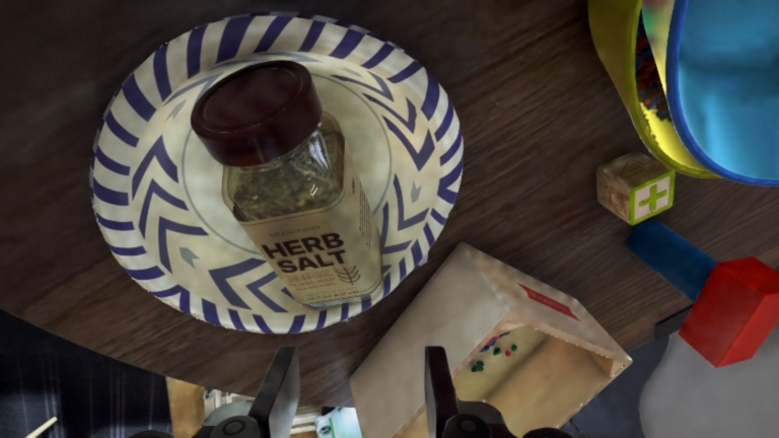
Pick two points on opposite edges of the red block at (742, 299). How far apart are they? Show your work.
Actual size ≈ 6.7 cm
Edges: (707, 359), (764, 263)
Apparent size = √((764 − 707)² + (359 − 263)²) = 112 px
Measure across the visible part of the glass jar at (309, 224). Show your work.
Actual size ≈ 5.1 cm
Edges: (259, 251), (366, 196)
Apparent size = √((366 − 259)² + (251 − 196)²) = 120 px
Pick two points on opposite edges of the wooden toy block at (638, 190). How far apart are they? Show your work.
Actual size ≈ 4.1 cm
Edges: (622, 156), (650, 216)
Apparent size = √((650 − 622)² + (216 − 156)²) = 66 px
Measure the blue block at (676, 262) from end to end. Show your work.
Actual size ≈ 5.7 cm
Edges: (633, 232), (705, 282)
Apparent size = √((705 − 633)² + (282 − 232)²) = 88 px
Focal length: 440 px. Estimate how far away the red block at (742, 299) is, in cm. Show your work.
Depth = focal length × actual size ÷ apparent size = 440 × 6.7 ÷ 112 = 26.3 cm
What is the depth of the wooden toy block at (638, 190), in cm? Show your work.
Depth = focal length × actual size ÷ apparent size = 440 × 4.1 ÷ 66 = 27.3 cm
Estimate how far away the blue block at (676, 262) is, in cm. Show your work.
Depth = focal length × actual size ÷ apparent size = 440 × 5.7 ÷ 88 = 28.5 cm
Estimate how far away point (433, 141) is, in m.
0.190
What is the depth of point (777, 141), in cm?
19.8
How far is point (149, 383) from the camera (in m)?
1.607
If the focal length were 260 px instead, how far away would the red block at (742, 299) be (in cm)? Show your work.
Depth = focal length × actual size ÷ apparent size = 260 × 6.7 ÷ 112 = 15.6 cm
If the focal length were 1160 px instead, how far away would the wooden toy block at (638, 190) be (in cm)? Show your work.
Depth = focal length × actual size ÷ apparent size = 1160 × 4.1 ÷ 66 = 72.1 cm
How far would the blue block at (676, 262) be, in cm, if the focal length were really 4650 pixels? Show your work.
Depth = focal length × actual size ÷ apparent size = 4650 × 5.7 ÷ 88 = 301.2 cm
